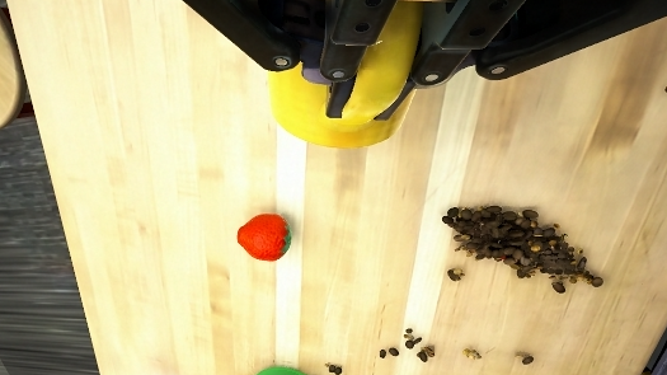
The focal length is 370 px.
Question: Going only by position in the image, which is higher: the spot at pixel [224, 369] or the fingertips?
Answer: The fingertips.

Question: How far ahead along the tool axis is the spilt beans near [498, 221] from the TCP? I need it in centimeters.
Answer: 13.6 centimetres.

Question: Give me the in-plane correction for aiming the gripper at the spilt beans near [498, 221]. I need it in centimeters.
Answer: Right: 14.1 centimetres, down: 3.9 centimetres.

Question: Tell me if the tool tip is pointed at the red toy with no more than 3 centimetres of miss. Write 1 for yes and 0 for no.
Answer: 0

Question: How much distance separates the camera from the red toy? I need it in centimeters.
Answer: 31.8 centimetres.

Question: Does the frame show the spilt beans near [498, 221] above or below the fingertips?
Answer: Below.

